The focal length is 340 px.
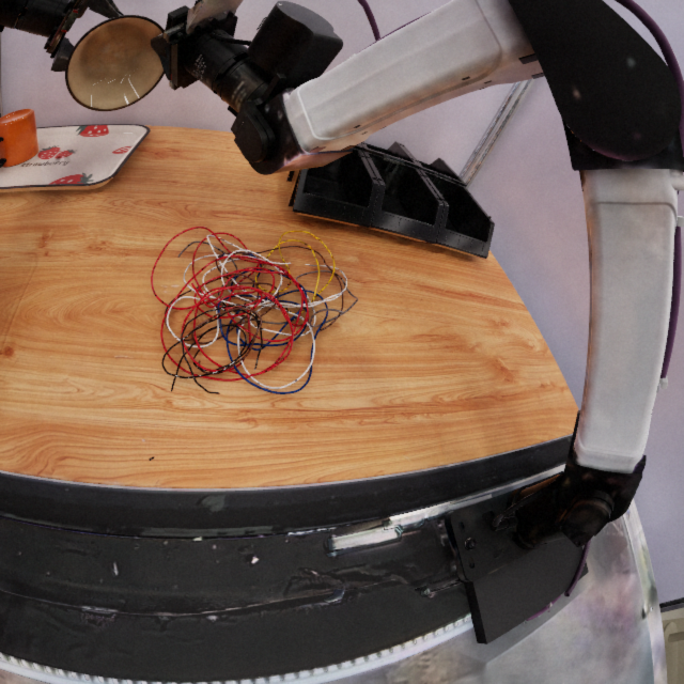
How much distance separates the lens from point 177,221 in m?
0.40

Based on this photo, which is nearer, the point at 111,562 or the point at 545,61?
the point at 545,61

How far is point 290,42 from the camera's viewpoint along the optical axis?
194 millimetres

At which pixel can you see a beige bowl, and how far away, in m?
(108, 75), 0.267 m

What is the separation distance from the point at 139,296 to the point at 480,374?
417 mm

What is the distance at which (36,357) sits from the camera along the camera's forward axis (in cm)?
22.9

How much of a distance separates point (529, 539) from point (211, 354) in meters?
0.35

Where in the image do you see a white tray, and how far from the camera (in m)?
(76, 166), 0.393 m

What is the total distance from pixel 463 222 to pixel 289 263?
16.03 inches

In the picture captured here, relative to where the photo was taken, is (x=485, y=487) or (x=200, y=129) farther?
(x=200, y=129)

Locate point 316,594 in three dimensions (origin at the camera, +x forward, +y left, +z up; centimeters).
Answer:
(20.8, 1.9, -19.1)

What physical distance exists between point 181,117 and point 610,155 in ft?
2.51

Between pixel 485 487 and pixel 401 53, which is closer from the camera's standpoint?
pixel 401 53

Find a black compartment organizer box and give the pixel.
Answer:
[415,203]

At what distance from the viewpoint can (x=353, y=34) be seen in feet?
1.59

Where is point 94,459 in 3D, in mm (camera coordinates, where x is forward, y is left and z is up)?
(209, 196, -93)

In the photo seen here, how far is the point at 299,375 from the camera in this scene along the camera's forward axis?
1.070ft

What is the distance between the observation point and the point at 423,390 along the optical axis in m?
0.37

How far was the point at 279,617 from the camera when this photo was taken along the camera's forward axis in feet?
0.61

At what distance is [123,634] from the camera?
5.39 inches
